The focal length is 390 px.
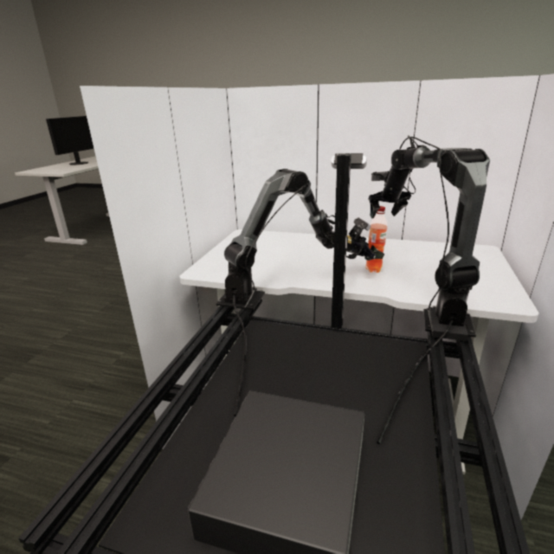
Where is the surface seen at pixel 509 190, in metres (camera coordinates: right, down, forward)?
(0.940, -0.352, 1.558)

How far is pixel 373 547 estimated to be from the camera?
568 mm

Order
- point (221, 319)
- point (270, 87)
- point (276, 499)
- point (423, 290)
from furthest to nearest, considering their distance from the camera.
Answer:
point (270, 87), point (423, 290), point (221, 319), point (276, 499)

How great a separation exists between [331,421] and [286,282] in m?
0.736

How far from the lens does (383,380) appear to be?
2.944ft

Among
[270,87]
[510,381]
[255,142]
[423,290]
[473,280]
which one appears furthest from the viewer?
[255,142]

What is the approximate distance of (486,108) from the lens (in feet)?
4.838

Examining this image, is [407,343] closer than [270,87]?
Yes

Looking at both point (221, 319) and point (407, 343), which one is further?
point (221, 319)

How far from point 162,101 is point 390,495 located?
1322mm

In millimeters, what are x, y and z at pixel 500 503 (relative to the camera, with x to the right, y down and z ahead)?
(347, 351, 598)

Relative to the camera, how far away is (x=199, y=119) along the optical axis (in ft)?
5.111

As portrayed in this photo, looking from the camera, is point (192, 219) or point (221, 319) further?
point (192, 219)

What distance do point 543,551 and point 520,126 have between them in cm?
147.1

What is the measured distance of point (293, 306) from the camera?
82.53 inches

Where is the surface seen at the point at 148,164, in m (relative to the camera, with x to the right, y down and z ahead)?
(-0.432, -0.377, 1.295)

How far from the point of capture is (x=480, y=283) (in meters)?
1.339

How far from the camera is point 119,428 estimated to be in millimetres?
759

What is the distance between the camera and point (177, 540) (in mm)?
585

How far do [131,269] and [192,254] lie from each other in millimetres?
379

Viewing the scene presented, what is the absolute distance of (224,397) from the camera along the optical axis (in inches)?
33.90

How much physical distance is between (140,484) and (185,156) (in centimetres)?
117.5

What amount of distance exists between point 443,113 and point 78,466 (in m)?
2.061
